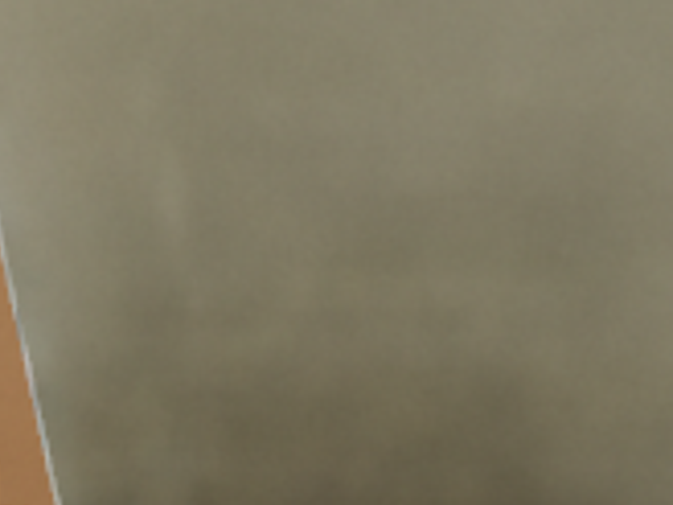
> Find the distance between point <551, 346> and the camera. Reply in plain English.
Looking through the camera, point <551, 346> is about 44 centimeters away.
> In this picture, how far from the camera is point <588, 424>? Reply in plain English.
In camera coordinates, point <588, 424> has a depth of 45 centimeters.
> How far away does point <576, 158> sit from the point where this was shot? Reply in plain English.
The camera sees point <576, 158> at a depth of 43 centimeters.
> Point <539, 400> and point <293, 293>: distance? Reply in plain English.
The estimated distance from point <293, 293> to point <539, 400> is 4 centimeters.
